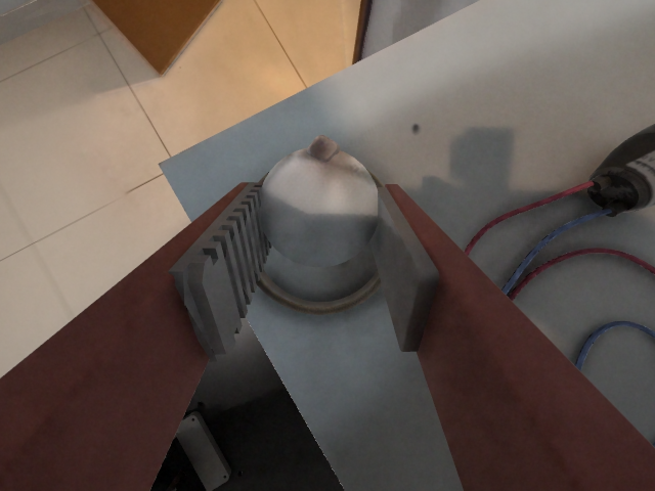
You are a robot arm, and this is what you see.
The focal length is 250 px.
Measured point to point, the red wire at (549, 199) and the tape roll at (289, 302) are 15.5 centimeters apart.
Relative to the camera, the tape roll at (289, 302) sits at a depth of 12.6 centimeters.
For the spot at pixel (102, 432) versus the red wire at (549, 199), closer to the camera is the spot at pixel (102, 432).
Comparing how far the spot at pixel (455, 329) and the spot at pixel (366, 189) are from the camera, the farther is the spot at pixel (366, 189).
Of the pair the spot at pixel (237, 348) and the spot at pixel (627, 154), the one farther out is the spot at pixel (237, 348).
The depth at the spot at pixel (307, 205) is 6.5 centimeters.
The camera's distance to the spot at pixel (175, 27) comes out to 88.0 centimeters.
